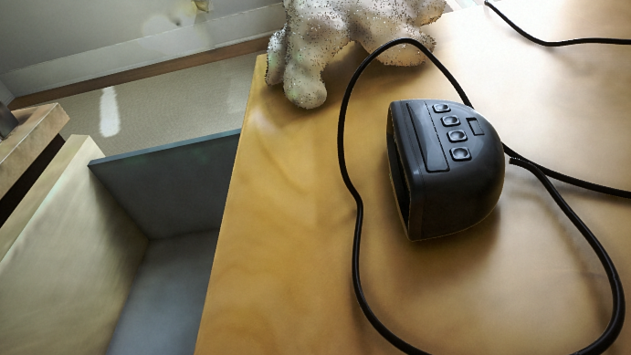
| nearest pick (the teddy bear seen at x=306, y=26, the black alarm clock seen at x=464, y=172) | the black alarm clock |
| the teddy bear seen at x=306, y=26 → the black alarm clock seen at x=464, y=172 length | 20 cm |
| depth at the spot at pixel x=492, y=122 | 29 cm |
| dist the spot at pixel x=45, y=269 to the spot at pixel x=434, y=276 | 42 cm |
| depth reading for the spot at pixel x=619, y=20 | 35 cm |
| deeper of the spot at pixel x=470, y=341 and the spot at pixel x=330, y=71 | the spot at pixel x=330, y=71 |
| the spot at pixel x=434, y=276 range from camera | 21 cm |
